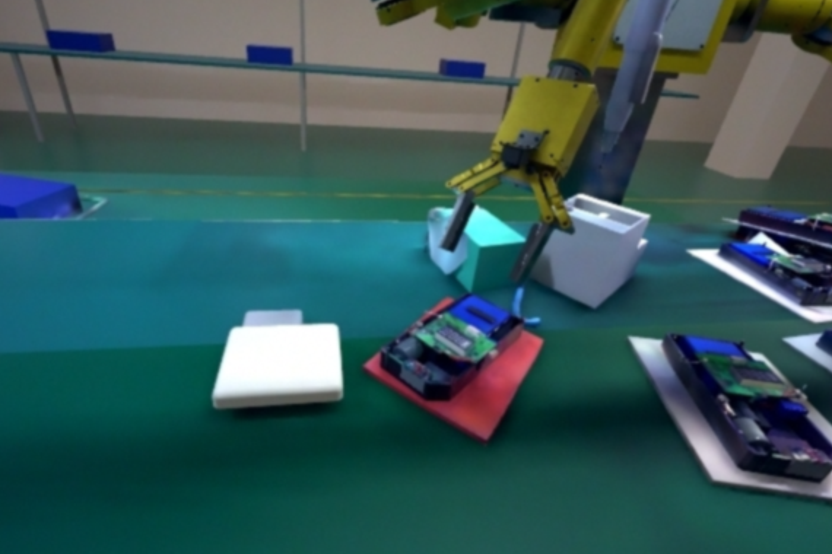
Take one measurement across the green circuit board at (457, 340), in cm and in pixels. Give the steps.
Actual size ≈ 8.2 cm
Edge pixels: (429, 323), (484, 356)
Size in the image = √((484 − 429)² + (356 − 323)²) = 64 px
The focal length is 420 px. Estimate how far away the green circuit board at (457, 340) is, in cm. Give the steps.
Depth = focal length × actual size / size in the image = 420 × 8.2 / 64 = 53.8 cm
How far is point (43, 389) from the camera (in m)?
0.47
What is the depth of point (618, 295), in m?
0.75
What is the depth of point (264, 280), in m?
0.70
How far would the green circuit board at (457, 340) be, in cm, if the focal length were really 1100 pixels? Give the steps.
Depth = focal length × actual size / size in the image = 1100 × 8.2 / 64 = 140.9 cm
